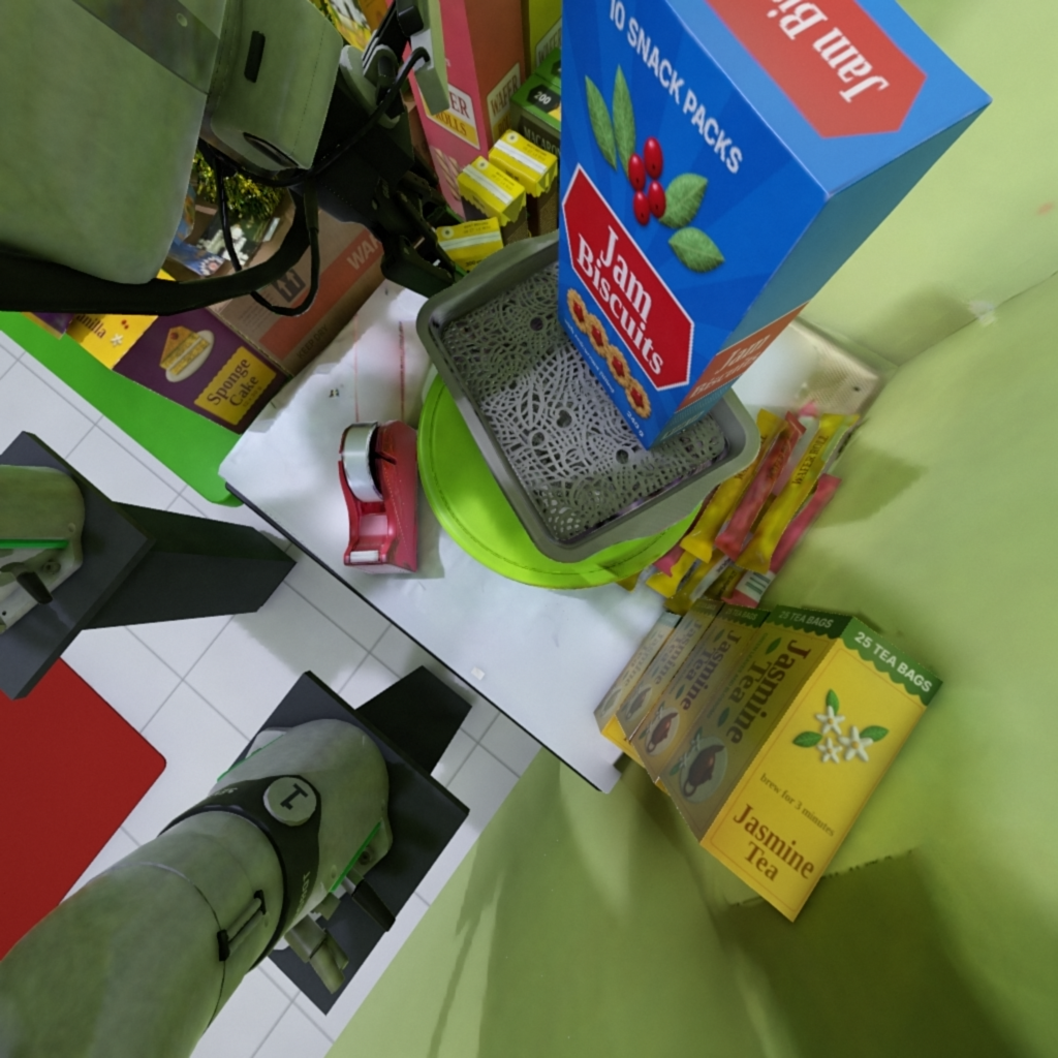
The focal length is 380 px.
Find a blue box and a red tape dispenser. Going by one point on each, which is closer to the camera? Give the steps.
Blue box: pixel (688, 141), depth ≈ 12.5 cm
Red tape dispenser: pixel (380, 474), depth ≈ 39.2 cm
Compare the depths: 12.5 < 39.2
Answer: blue box
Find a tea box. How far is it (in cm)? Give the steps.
Location: (764, 816)
Opposite edges: (718, 860), (871, 629)
Apparent size = √((871 − 718)² + (860 − 629)²) = 277 px
Physical size ≈ 13.9 cm
Distance = focal length × physical size ÷ apparent size = 380 × 13.9 ÷ 277 = 19.1 cm
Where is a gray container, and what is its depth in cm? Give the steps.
Location: (528, 259)
Opposite edges: (501, 248), (670, 526)
Apparent size = √((670 − 501)² + (526 − 248)²) = 325 px
Physical size ≈ 26.3 cm
Distance = focal length × physical size ÷ apparent size = 380 × 26.3 ÷ 325 = 30.8 cm
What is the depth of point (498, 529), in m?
0.389
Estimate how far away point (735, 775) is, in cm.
19.4
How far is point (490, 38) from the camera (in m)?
0.330
